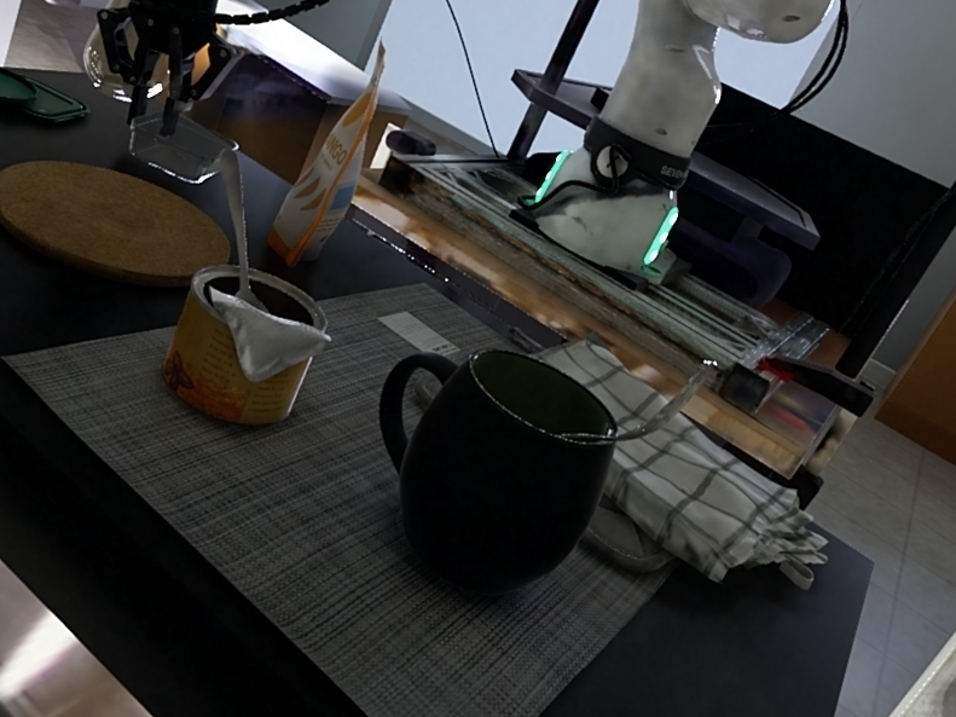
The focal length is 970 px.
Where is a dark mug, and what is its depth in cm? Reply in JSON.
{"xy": [470, 480], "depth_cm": 48.1}
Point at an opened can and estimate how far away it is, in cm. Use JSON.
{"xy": [222, 371], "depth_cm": 55.6}
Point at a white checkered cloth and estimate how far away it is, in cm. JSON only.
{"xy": [677, 461], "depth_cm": 69.0}
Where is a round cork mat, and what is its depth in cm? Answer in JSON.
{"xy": [132, 213], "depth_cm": 76.2}
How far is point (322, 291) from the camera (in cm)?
79.8
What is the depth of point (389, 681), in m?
0.43
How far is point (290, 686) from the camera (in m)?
0.42
